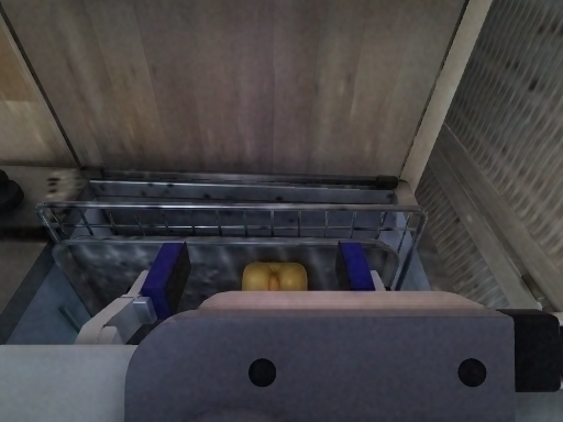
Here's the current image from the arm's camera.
The depth at the point at column 256, row 391 is 6.7 cm.
In the real scene, the point at column 39, row 213 and the point at column 256, row 391 are separated by 22.5 cm, point to point.
The estimated distance from the point at column 236, row 296 to the point at column 269, row 409 is 3.1 cm.
